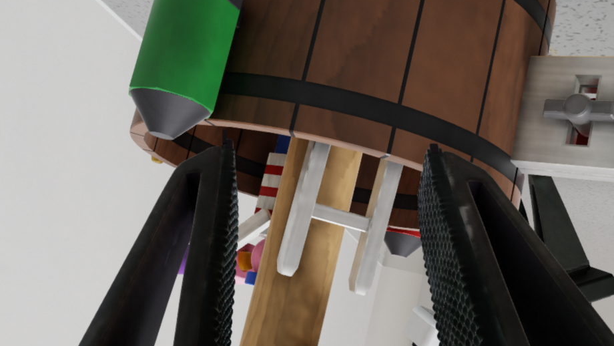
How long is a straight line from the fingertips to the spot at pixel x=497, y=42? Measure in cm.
6.3 cm.

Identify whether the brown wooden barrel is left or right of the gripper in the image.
Right.

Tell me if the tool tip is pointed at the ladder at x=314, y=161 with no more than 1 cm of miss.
No.

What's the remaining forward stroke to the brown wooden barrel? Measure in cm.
4.2 cm.

